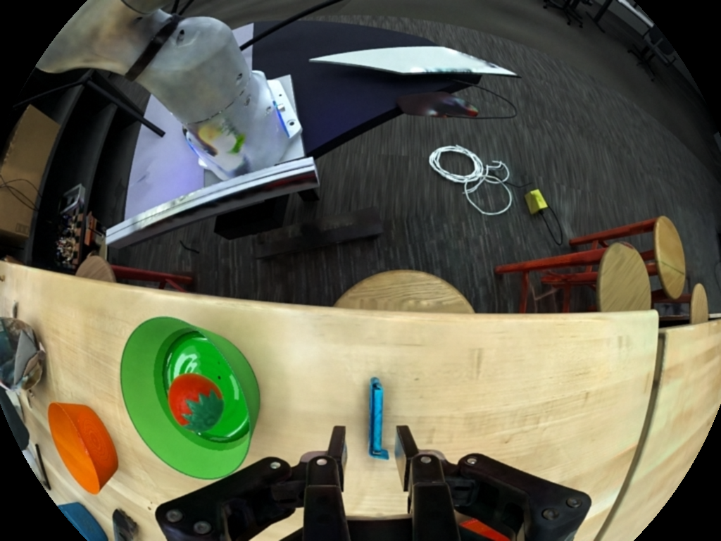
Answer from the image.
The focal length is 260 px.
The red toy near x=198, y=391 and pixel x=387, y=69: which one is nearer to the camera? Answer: the red toy near x=198, y=391
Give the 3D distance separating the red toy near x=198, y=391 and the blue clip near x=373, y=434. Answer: 0.124 metres
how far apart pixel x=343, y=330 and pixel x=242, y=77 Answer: 0.290 metres
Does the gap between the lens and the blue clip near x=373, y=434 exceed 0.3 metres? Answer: no
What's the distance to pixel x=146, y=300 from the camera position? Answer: 0.189 metres
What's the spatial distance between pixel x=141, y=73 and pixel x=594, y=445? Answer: 0.588 metres
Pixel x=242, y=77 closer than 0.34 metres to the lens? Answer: yes
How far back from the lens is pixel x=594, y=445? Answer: 0.161 metres
